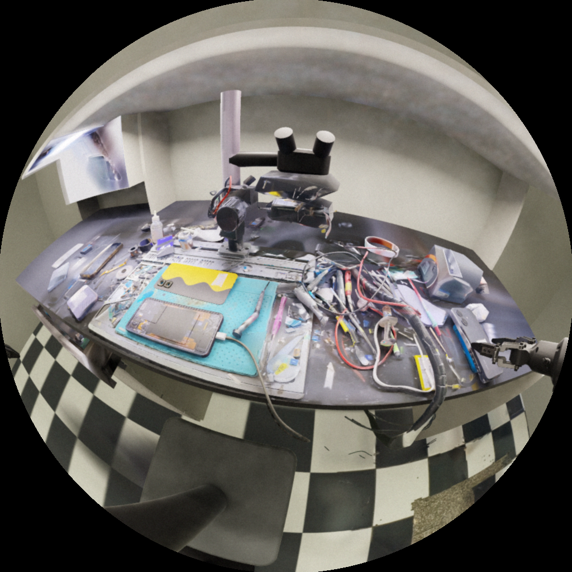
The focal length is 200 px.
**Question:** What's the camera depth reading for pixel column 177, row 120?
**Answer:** 51.4 cm

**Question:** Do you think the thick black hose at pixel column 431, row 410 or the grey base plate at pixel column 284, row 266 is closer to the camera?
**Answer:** the thick black hose

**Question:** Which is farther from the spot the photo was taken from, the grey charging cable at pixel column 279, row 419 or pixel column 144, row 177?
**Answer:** pixel column 144, row 177

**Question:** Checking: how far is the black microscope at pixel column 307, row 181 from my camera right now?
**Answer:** 26.8 cm

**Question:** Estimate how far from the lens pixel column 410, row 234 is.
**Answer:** 62.8 cm

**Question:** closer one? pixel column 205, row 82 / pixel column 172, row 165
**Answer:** pixel column 205, row 82

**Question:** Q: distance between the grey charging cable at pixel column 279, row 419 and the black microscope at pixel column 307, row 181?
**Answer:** 33.2 cm

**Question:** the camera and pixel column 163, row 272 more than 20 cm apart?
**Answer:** yes

